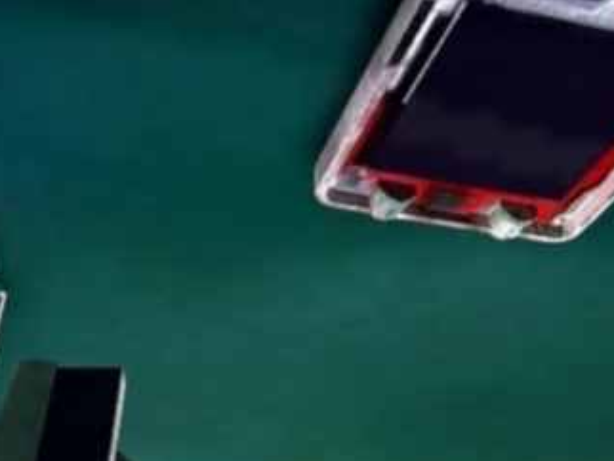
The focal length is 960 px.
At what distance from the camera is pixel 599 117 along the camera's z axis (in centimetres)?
17.3

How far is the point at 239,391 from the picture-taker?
0.951 feet

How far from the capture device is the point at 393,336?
26.1 centimetres

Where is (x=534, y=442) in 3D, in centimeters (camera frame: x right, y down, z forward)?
(7.8, 7.3, 33.2)

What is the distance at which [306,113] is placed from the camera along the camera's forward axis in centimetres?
18.2

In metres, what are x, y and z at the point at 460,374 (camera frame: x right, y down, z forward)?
(0.045, 0.042, 0.283)

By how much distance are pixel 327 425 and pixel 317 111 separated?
0.158m

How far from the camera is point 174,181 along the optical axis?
7.85 inches

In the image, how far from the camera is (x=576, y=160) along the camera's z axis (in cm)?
18.4

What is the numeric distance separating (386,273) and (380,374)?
0.058 metres

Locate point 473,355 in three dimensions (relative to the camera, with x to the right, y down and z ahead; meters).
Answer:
(0.047, 0.035, 0.273)

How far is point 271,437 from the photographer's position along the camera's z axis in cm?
32.2

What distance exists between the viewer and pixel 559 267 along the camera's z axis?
9.18 inches

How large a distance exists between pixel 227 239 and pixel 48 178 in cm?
4.3

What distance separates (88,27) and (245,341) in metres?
0.121

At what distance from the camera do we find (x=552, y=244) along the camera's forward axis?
0.224 meters
